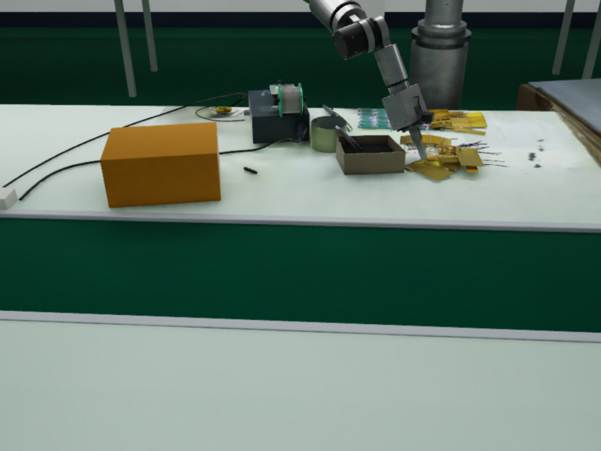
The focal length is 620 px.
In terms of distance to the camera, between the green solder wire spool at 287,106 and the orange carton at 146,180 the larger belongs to the green solder wire spool.
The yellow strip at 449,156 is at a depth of 1.42 m.
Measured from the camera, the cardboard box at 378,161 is 1.37 m away.
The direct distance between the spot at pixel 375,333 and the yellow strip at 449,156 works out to 0.63 m.
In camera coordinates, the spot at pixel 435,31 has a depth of 1.70 m.
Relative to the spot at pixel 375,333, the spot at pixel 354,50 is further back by 0.39 m.
